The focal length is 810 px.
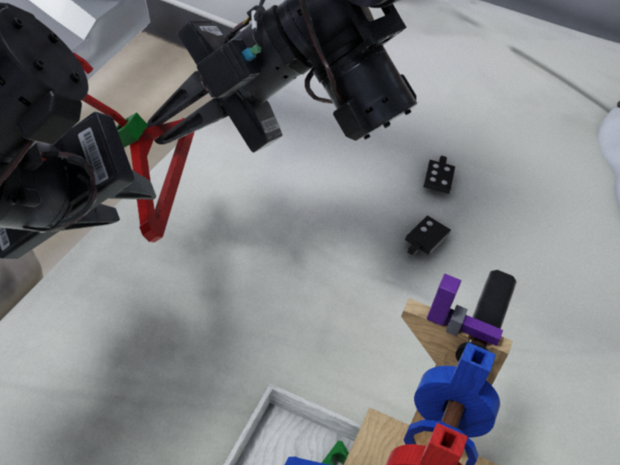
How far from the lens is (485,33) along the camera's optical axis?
45.67 inches

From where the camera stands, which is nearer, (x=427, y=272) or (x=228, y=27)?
(x=427, y=272)

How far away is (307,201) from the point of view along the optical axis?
2.870 feet

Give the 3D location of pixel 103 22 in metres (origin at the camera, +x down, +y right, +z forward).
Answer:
(-0.207, -0.204, 0.809)

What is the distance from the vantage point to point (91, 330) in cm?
72.1

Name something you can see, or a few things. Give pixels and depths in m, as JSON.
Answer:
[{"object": "red hanger", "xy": [150, 229], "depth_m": 0.605}, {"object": "blue disc", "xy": [467, 385], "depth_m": 0.487}]

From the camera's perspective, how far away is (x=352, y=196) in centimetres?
89.2

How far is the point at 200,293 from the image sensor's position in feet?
2.51

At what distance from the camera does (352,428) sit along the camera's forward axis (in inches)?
25.59

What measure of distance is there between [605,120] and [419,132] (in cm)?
24.3

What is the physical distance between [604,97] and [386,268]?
45.4 cm

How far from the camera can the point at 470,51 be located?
3.679 ft

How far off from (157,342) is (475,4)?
2.497 ft

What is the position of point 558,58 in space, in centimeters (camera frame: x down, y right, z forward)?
(-24.2, 34.6, 113.4)

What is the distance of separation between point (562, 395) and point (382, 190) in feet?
0.97

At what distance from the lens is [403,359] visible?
2.442 feet

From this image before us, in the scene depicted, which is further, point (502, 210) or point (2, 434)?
point (502, 210)

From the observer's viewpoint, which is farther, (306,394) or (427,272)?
(427,272)
